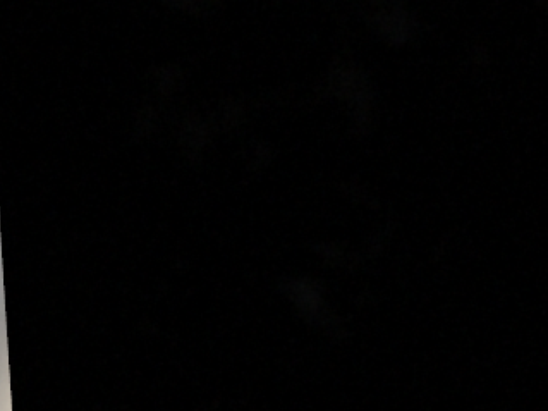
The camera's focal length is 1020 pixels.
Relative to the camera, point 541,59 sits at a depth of 2.1 meters.
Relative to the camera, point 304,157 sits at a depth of 2.2 meters.
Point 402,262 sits 2.3 meters from the camera.
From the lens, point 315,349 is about 2.3 meters away.
